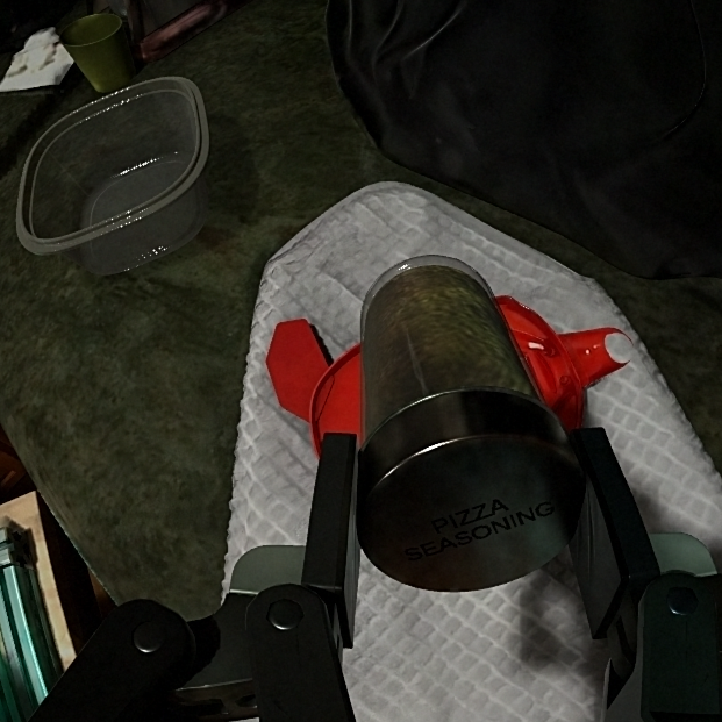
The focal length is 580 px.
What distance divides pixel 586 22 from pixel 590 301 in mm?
219

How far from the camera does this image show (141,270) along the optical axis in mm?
487

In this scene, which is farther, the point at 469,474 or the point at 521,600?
the point at 521,600

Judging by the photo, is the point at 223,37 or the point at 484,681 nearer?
the point at 484,681

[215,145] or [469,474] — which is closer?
[469,474]

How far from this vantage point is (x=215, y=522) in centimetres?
38.1

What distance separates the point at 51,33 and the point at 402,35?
22.96 inches

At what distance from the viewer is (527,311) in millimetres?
376

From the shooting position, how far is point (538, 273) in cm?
41.2

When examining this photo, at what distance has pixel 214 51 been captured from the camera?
0.629 m

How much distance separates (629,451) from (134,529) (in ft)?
1.123

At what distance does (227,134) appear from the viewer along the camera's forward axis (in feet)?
1.806

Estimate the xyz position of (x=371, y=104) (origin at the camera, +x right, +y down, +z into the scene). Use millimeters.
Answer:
(8, -249, 522)

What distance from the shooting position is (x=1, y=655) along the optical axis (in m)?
0.474

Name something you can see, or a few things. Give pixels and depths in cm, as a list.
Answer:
- clear plastic tub (97, 161): 52.8 cm
- crumpled white paper towel (42, 48): 66.6 cm

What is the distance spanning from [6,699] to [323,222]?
56.7 cm

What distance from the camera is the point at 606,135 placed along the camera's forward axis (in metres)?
0.386

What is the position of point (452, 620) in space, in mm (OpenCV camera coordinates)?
(52, 160, 327)
